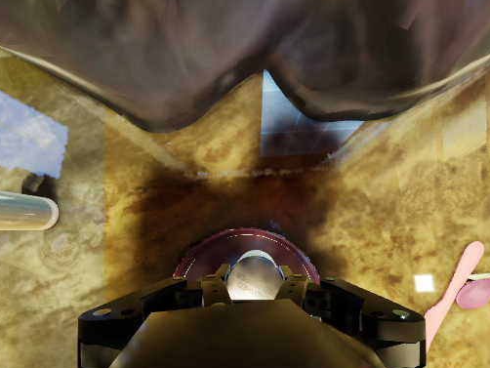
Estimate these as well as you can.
The distance separating the coral pink knife @ (462, 273) from the fingertips is 283 mm.
Aligning the fingers with the seasoning container @ (16, 205), as seen in the wrist camera, takes a vertical move of 62 mm up.
The arm's lateral step to align the jaws with the purple utensil @ (474, 290) is 274 mm right.
